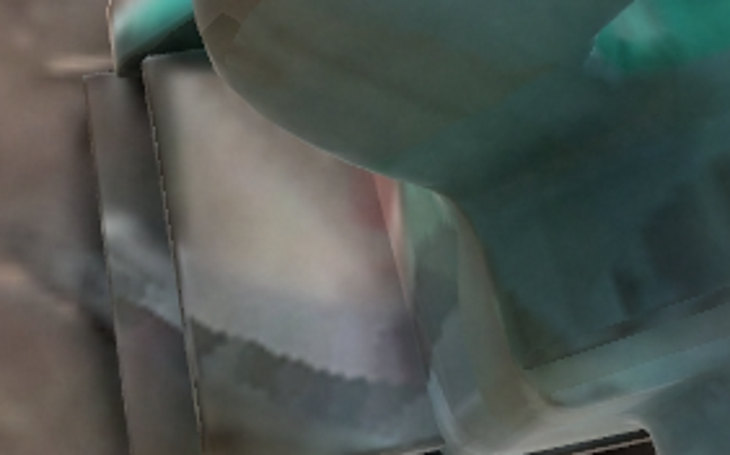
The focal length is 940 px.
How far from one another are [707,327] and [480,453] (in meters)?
0.06

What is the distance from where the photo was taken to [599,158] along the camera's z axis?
0.11 metres

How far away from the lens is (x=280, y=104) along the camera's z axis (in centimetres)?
9.2

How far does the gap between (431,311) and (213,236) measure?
0.137 feet

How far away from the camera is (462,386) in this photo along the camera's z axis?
0.14 m

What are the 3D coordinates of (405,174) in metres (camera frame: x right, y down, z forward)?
(0.005, -0.006, 0.115)

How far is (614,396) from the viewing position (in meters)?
0.12

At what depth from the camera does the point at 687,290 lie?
0.11m

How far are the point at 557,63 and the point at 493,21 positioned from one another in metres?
0.01

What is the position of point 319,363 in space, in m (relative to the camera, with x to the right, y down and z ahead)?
(-0.008, 0.023, 0.159)

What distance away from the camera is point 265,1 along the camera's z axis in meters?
0.08

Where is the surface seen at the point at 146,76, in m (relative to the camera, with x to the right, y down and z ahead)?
(-0.041, -0.029, 0.176)

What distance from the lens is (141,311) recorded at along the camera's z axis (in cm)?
16.8

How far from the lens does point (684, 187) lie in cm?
10.8

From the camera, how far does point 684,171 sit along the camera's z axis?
0.11 metres
